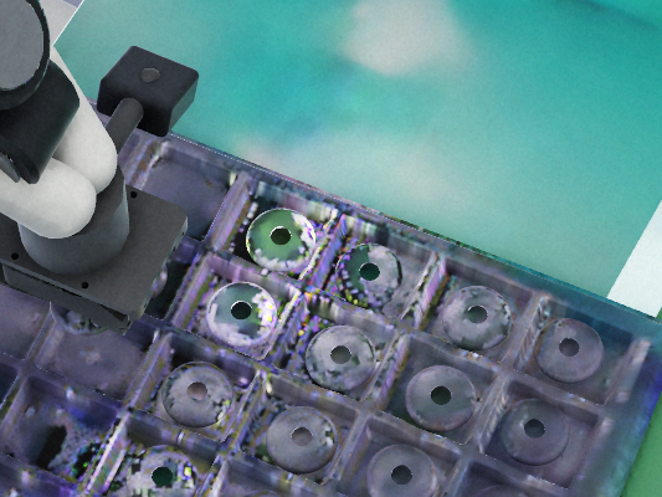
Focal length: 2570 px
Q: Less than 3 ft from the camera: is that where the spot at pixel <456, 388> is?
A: Nope
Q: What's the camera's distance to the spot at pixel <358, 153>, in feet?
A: 5.1 ft
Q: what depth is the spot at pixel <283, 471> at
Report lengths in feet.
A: 4.7 ft
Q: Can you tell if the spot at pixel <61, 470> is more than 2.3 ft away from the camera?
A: Yep
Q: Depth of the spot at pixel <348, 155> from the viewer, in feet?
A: 5.1 ft
